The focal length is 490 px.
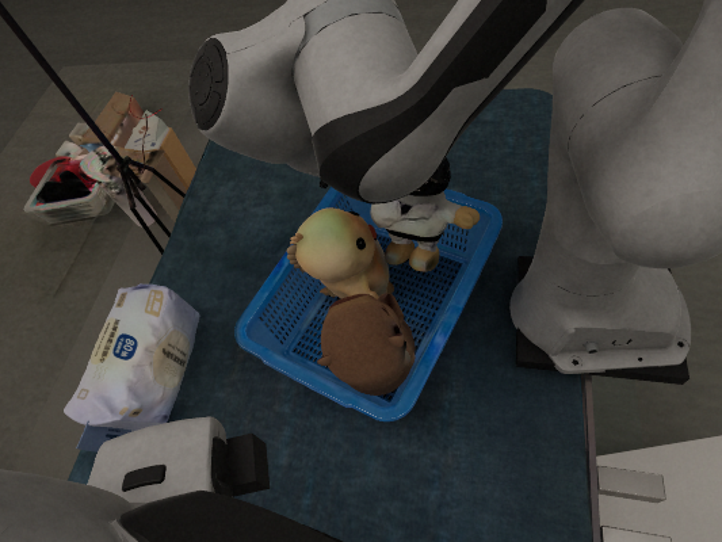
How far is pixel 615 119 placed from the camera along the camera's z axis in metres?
0.389

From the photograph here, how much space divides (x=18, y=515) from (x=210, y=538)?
0.144ft

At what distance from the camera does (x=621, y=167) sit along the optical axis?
375mm

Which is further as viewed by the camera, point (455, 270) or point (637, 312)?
point (455, 270)

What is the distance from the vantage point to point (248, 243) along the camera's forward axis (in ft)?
2.914

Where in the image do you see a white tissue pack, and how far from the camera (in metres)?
[156, 329], 0.678 metres

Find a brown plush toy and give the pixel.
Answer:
(375, 348)

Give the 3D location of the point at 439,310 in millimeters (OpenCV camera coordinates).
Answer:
(118, 61, 758)

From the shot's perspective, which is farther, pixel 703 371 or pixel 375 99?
pixel 703 371

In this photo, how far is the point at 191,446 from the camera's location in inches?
9.48

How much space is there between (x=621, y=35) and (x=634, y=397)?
120.2cm

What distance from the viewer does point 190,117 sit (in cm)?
230.9

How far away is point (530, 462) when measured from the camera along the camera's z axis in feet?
2.075

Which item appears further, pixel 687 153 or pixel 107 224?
pixel 107 224

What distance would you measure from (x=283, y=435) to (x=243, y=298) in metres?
0.245

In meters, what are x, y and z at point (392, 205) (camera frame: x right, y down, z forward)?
(0.040, -0.086, 0.649)

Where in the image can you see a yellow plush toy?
[331,240]

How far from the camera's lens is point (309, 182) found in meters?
0.946

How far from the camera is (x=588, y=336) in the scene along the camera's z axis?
629 mm

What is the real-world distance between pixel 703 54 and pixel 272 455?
630 mm
